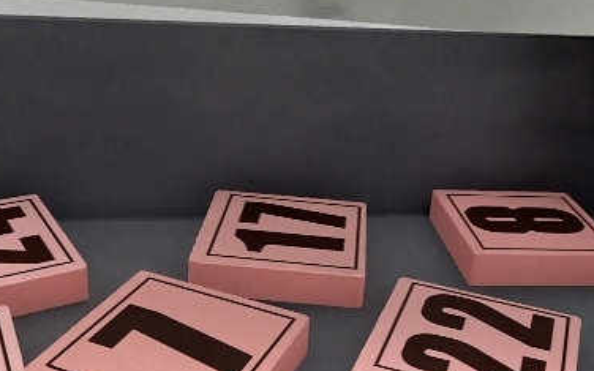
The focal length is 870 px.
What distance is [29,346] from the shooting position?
0.442 ft

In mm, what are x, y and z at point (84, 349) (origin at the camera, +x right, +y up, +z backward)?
(-30, -23, -123)

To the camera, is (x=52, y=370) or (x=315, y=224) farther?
(x=315, y=224)

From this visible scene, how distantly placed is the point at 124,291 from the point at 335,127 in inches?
2.41

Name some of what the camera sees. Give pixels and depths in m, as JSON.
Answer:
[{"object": "number tile", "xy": [289, 236], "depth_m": 0.158}]

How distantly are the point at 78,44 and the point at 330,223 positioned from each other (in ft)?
0.191

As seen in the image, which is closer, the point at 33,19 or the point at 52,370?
the point at 52,370

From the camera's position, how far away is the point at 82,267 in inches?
5.67

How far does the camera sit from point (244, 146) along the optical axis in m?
0.177

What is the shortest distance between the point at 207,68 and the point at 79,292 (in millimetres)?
51

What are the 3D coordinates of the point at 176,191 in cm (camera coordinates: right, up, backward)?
(-2.4, -0.1, -17.6)

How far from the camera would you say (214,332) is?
0.422 ft

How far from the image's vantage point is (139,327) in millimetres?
129

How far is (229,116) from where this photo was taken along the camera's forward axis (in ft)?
0.573

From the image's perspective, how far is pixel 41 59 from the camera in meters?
0.165

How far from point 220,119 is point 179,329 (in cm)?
5.7

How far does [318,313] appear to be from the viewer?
0.483 feet
